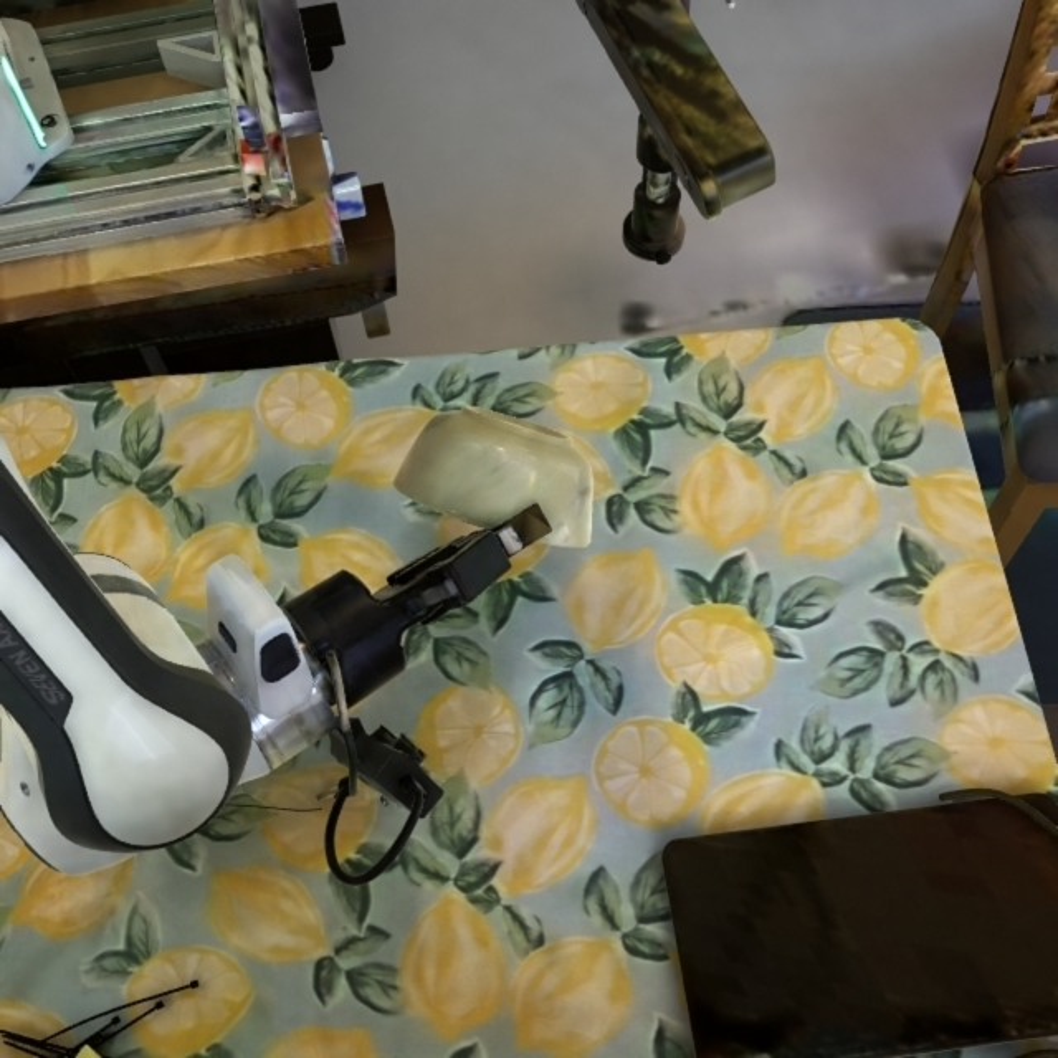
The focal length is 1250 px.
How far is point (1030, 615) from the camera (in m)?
1.69
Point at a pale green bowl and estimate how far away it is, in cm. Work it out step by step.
Pixel: (467, 478)
Edge pixels: (411, 447), (591, 499)
Apparent span = sqrt((591 - 411)**2 + (499 - 447)**2) = 187 px
Physical span ~ 12.7 cm
Depth = focal length * physical span / apparent span = 1250 * 12.7 / 187 = 84.9 cm
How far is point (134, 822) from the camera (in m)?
0.57
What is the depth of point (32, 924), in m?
0.81
